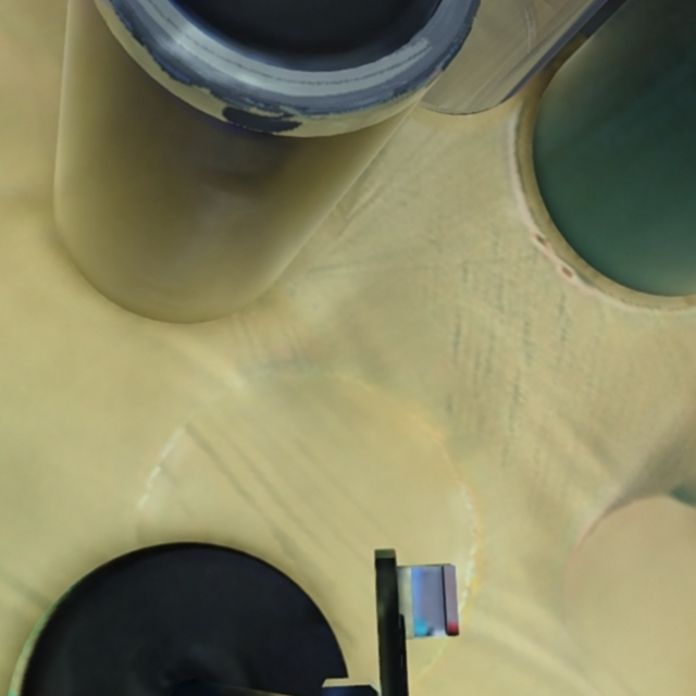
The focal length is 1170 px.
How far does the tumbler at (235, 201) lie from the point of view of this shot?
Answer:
9.9 inches
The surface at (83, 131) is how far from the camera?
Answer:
10.4 inches
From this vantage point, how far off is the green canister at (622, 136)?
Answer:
13.8 inches
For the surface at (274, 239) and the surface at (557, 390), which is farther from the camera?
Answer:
the surface at (557, 390)
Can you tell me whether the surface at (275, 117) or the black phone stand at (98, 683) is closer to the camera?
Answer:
the surface at (275, 117)
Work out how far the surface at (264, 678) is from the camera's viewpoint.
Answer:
13.3 inches
